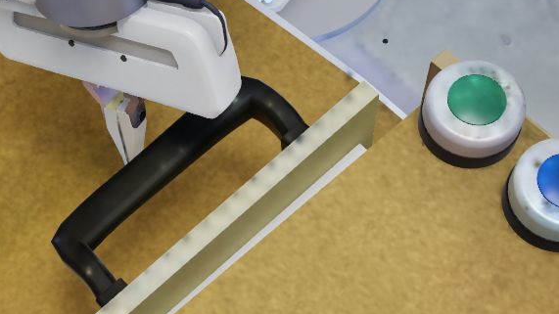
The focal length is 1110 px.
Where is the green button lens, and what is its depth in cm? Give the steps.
Pixel: (482, 106)
Edge pixels: (447, 100), (506, 100)
Span in the image = 506 - 447 = 59 px
Physical span ≈ 3.9 cm
Depth = focal length * physical span / span in the image = 1110 * 3.9 / 59 = 73.4 cm
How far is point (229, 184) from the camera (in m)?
1.03
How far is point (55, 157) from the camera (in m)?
1.05
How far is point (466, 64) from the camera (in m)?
0.77
